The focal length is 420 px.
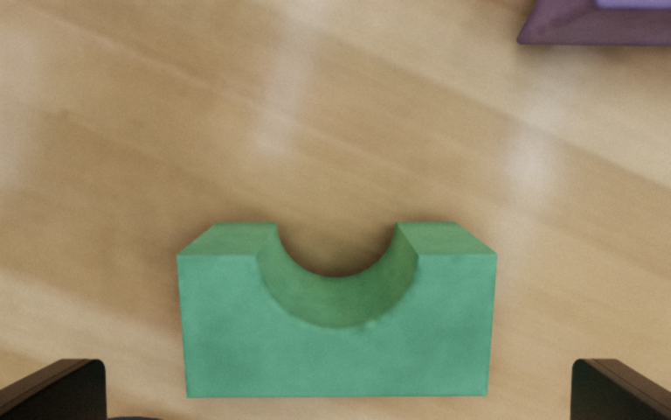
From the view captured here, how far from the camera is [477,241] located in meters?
0.107

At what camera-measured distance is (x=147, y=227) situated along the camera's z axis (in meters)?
0.132

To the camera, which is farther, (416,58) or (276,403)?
(276,403)

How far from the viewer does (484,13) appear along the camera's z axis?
121 mm

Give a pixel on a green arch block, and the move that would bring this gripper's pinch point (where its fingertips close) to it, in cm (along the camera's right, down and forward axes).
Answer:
(410,315), offset (1.7, -1.1, 0.8)

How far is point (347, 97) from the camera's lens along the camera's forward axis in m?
0.125

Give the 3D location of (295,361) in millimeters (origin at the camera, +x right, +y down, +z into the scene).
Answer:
(-9, 36, 101)

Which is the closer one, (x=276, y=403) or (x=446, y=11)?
(x=446, y=11)

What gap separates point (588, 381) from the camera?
0.072m

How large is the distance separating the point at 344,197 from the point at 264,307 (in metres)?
0.046

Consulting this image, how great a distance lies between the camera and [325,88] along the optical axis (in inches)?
4.89

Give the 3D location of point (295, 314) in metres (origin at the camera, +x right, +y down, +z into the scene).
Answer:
(-0.009, 0.025, 0.101)

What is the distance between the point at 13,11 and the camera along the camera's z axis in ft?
0.393

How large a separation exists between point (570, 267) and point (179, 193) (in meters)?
0.125

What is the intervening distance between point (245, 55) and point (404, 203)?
0.211ft

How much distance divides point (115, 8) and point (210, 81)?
0.033m

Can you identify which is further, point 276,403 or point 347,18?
point 276,403

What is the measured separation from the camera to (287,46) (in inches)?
4.80
